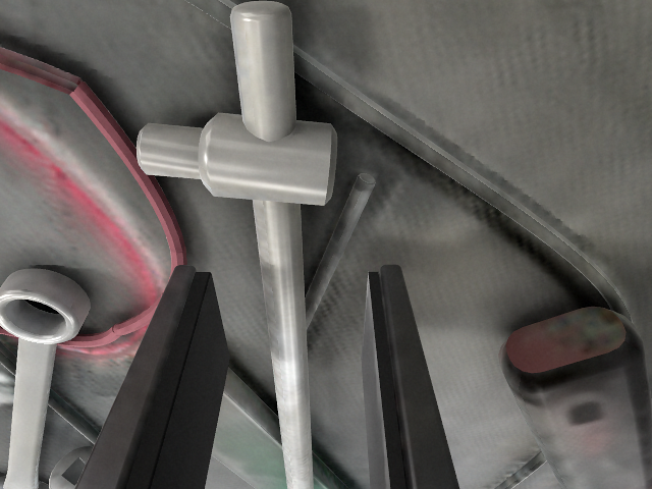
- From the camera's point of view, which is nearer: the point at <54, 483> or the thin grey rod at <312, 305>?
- the thin grey rod at <312, 305>
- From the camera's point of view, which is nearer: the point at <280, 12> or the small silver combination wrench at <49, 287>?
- the point at <280, 12>
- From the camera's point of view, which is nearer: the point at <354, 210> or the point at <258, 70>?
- the point at <258, 70>
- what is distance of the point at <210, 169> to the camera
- 76 mm
